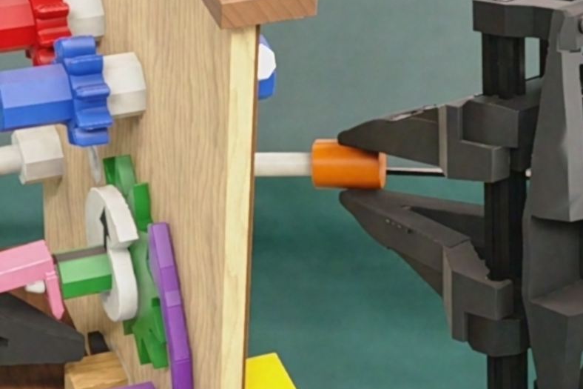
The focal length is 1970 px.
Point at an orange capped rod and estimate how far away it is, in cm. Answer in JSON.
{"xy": [339, 161], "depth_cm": 68.5}
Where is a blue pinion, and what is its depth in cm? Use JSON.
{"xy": [68, 79], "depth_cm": 59.1}
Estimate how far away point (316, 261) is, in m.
0.85
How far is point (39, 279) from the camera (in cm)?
62.5
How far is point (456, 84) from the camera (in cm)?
88.0
